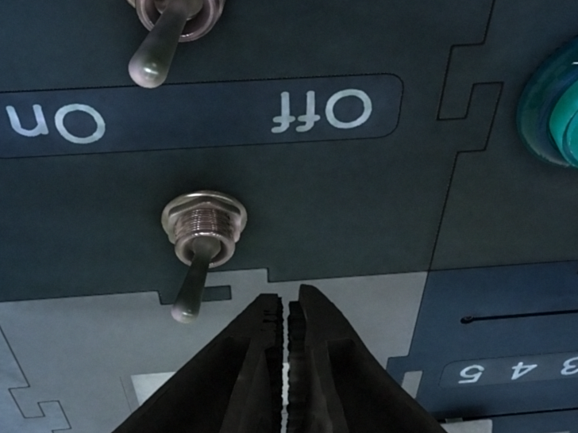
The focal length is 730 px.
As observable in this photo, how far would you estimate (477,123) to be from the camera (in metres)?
0.14

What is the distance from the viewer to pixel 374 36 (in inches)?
4.77

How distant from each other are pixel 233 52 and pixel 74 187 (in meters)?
0.04

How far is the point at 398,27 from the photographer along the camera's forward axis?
0.394ft

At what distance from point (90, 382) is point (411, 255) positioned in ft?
0.30

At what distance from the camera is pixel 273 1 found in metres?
0.11

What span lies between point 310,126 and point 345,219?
0.03 meters

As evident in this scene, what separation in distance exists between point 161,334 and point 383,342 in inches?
2.27

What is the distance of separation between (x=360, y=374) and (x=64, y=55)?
6.9 cm

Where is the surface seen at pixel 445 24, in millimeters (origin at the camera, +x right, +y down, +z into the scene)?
(26, -32, 121)

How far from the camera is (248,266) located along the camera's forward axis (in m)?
0.16

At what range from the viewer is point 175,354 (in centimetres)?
18.7

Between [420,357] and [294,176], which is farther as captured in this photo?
[420,357]

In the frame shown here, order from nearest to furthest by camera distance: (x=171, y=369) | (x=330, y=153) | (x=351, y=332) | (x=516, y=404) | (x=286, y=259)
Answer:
(x=351, y=332) < (x=330, y=153) < (x=286, y=259) < (x=171, y=369) < (x=516, y=404)

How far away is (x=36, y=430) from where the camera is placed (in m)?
0.21

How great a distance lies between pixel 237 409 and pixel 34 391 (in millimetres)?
120

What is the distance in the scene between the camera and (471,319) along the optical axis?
0.19 m

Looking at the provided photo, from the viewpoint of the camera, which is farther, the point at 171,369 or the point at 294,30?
the point at 171,369

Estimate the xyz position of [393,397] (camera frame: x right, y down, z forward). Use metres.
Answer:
(0.014, 0.024, 0.096)

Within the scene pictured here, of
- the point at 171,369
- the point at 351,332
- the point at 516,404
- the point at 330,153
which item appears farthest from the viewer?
the point at 516,404

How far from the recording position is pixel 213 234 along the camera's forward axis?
0.14m

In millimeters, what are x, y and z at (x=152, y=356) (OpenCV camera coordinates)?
(-35, 36, 187)

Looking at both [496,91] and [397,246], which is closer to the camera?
[496,91]
